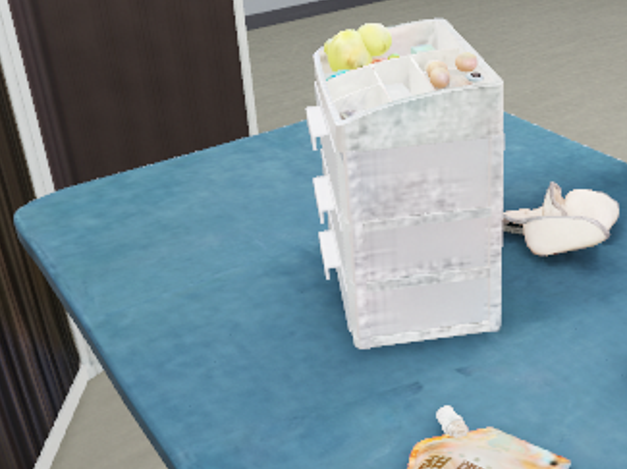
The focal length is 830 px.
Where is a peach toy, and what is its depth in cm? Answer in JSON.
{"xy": [440, 68], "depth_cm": 68.6}
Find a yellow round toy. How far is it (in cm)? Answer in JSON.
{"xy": [367, 39], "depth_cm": 79.7}
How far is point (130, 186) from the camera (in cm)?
109.5
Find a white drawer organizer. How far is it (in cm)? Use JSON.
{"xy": [442, 226], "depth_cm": 72.2}
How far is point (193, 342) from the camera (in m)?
0.786
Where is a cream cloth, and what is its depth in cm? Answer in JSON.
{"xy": [543, 234], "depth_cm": 88.4}
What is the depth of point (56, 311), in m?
1.749
